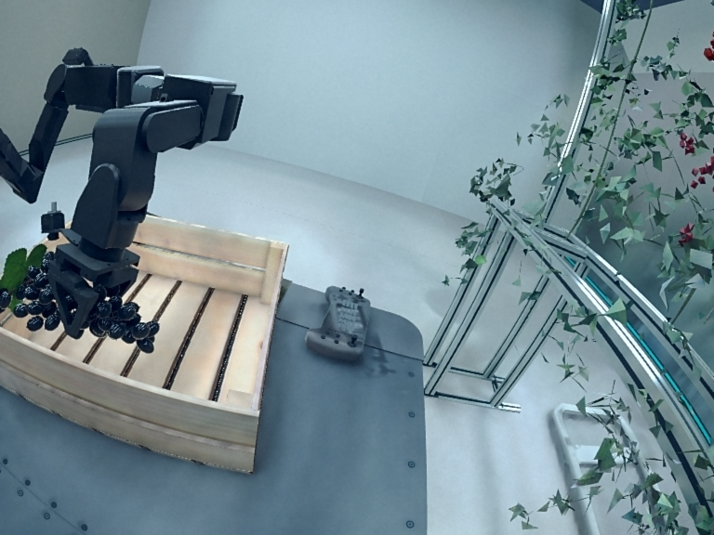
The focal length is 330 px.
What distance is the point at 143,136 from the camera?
0.264 m

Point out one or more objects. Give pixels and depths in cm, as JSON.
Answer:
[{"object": "gray handheld remote controller", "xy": [350, 325], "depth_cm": 61.9}]

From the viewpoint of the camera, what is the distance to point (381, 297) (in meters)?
1.710

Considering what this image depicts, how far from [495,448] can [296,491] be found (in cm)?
95.7

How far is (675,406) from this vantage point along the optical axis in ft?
0.779

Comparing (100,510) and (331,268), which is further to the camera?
(331,268)

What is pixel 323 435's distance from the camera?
1.407 feet

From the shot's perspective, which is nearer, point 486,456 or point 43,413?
point 43,413

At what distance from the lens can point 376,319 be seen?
719mm

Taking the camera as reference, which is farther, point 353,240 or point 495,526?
point 353,240

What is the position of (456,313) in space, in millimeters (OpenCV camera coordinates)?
(371, 172, 1192)

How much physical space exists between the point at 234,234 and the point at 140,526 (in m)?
0.495

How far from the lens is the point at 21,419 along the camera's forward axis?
0.811 feet

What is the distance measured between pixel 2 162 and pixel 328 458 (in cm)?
109.7

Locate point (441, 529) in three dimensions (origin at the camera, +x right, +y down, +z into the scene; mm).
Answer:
(236, 736, 700)

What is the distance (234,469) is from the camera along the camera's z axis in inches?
13.21

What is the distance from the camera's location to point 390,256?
218.8 centimetres

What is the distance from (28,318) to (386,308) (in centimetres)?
146.2
